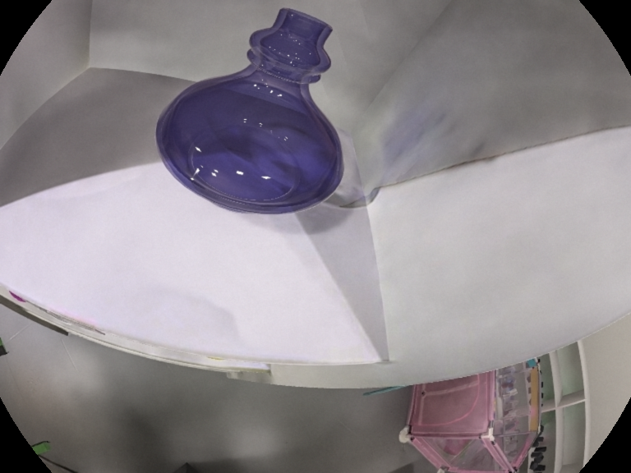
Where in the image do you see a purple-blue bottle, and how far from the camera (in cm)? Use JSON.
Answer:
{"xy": [232, 120], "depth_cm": 11.7}

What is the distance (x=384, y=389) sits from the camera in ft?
2.33

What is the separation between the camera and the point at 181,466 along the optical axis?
0.58 meters
